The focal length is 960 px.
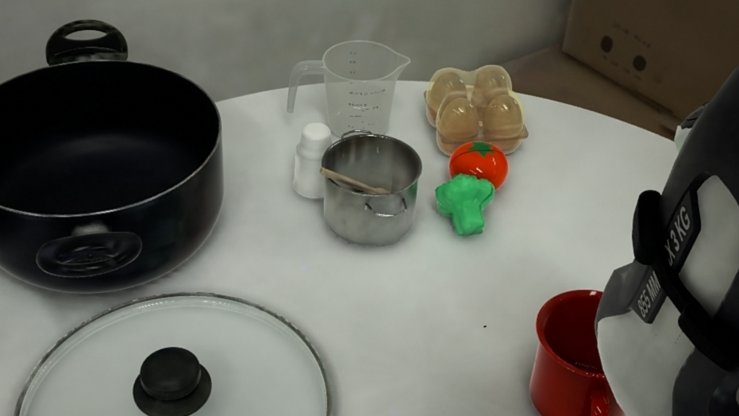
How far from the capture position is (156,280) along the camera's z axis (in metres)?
0.88

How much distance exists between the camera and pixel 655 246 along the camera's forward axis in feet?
1.09

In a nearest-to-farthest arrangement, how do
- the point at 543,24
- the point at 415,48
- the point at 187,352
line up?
the point at 187,352, the point at 415,48, the point at 543,24

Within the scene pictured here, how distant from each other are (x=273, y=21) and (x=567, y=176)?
492mm

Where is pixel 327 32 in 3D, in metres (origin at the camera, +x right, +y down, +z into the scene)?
(-0.060, -0.249, 1.372)

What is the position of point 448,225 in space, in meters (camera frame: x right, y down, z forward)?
(0.079, 0.018, 0.956)

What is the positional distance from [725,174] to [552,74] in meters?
1.33

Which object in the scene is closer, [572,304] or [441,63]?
[572,304]

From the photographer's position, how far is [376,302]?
2.856 ft

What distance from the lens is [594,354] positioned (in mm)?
812

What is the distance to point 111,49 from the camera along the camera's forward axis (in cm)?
98.5

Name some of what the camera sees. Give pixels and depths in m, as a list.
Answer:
- green toy vegetable [452,196]: 0.928 m
- black pot [148,153]: 1.011 m
- clear measuring jug [352,83]: 0.997 m
- wooden spoon [353,183]: 0.907 m

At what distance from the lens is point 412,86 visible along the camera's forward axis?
1.15 meters

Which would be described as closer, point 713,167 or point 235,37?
point 713,167

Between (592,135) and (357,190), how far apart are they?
11.29 inches

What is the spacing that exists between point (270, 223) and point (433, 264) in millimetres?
166

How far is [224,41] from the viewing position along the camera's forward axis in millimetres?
1275

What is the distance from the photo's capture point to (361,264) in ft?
2.98
